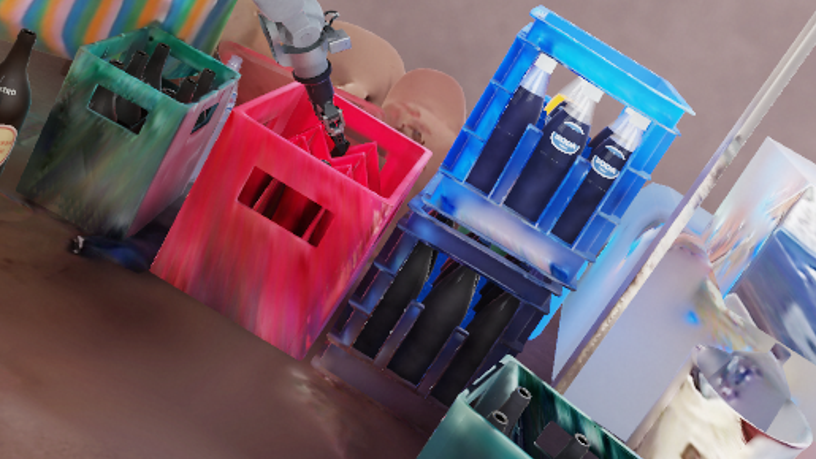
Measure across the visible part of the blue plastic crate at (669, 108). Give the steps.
True size: about 30.8 cm
Edges: (477, 101), (636, 196)
Apparent size = sqrt((636 - 477)^2 + (196 - 101)^2) = 185 px
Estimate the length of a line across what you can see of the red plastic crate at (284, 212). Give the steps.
True size: about 32.0 cm
Edges: (206, 160), (369, 258)
Apparent size = sqrt((369 - 206)^2 + (258 - 160)^2) = 190 px
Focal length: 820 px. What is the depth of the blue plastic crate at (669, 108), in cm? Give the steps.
Depth = focal length * true size / apparent size = 820 * 30.8 / 185 = 136.5 cm
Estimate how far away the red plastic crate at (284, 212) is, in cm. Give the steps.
Depth = focal length * true size / apparent size = 820 * 32.0 / 190 = 138.1 cm
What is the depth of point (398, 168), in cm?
176.4
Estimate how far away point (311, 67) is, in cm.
145.4
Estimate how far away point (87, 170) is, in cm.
141.0
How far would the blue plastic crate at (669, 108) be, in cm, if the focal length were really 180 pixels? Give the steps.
Depth = focal length * true size / apparent size = 180 * 30.8 / 185 = 30.0 cm
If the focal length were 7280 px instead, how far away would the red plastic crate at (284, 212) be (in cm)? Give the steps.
Depth = focal length * true size / apparent size = 7280 * 32.0 / 190 = 1226.1 cm
